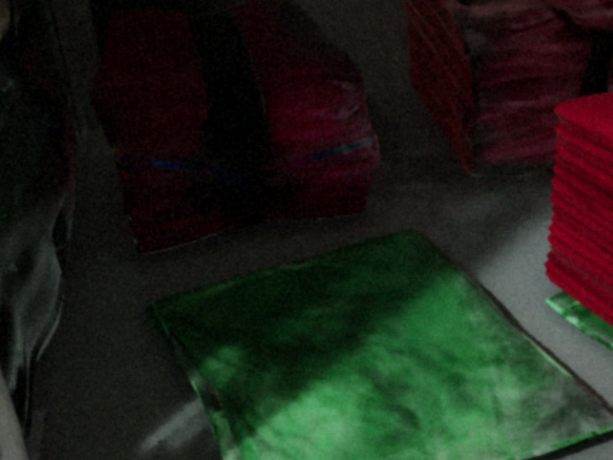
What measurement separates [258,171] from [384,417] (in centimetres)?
25.0

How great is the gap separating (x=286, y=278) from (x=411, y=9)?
14.69 inches

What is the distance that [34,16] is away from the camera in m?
0.773

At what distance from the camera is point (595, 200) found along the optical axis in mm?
564

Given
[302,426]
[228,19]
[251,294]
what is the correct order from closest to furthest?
[302,426] → [251,294] → [228,19]

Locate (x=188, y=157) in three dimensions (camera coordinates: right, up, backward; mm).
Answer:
(-86, 53, -677)

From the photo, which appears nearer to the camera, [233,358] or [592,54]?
[233,358]

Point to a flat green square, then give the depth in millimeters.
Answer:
[430,356], 558 millimeters

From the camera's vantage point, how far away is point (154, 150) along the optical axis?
67.1cm

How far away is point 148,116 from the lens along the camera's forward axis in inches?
25.99

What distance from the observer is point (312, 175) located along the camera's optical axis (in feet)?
2.332

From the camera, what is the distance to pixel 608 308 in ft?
1.897

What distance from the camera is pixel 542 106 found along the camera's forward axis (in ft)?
2.447

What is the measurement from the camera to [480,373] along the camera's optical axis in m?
0.541

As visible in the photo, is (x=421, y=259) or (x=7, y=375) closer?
(x=7, y=375)

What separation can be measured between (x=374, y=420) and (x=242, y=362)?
0.097m

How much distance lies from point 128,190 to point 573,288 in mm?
320

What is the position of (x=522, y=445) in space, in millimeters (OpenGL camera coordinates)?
(113, -112, -491)
